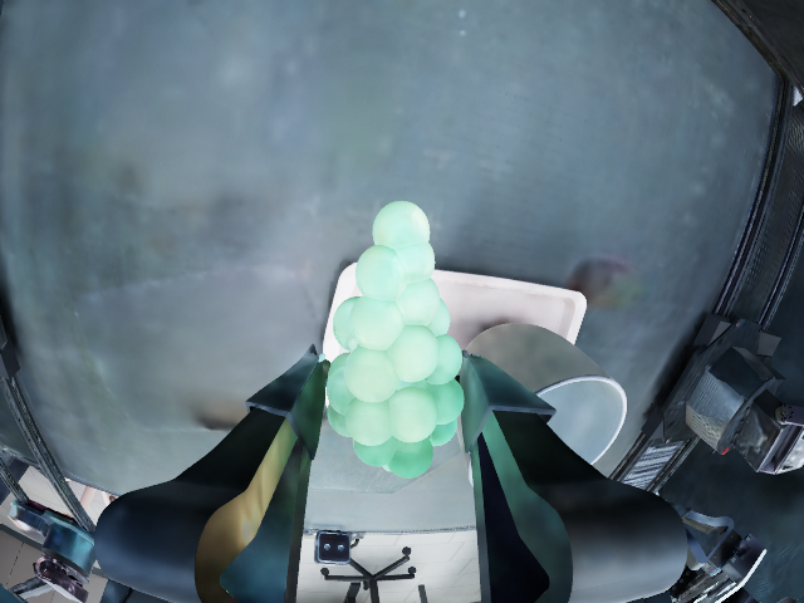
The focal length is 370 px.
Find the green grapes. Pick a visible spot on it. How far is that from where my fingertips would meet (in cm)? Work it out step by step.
Where the fingertips would meet: at (394, 368), depth ≈ 11.1 cm
Green grapes: at (368, 397), depth ≈ 8.7 cm
Ahead = object depth − fingertip depth = 8.7 − 11.1 = -2.4 cm
Right of the fingertips ≈ -0.6 cm
Down from the fingertips ≈ 0.3 cm
Total distance = √(ahead² + right² + down²) = √((-2.4)² + (-0.6)² + 0.3²) = 2.5 cm
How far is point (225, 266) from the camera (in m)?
0.252
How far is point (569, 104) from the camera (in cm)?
23.1
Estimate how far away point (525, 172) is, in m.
0.252
